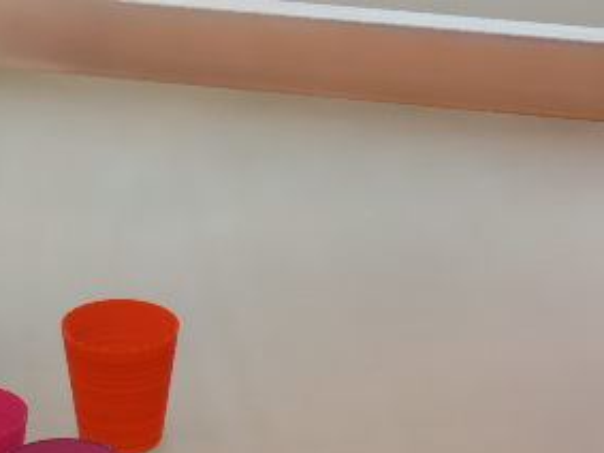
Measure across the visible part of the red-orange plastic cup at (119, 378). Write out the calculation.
Real span ≈ 6.5 cm
Edges: (68, 378), (170, 378)
Apparent span = 170 − 68 = 102 px
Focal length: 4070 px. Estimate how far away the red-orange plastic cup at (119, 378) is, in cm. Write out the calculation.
Depth = focal length × real span / apparent span = 4070 × 6.5 / 102 = 259.4 cm
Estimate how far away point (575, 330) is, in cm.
276.7
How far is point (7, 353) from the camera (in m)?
2.744
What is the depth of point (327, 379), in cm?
270.4
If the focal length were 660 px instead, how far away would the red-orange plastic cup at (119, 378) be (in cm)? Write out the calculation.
Depth = focal length × real span / apparent span = 660 × 6.5 / 102 = 42.1 cm
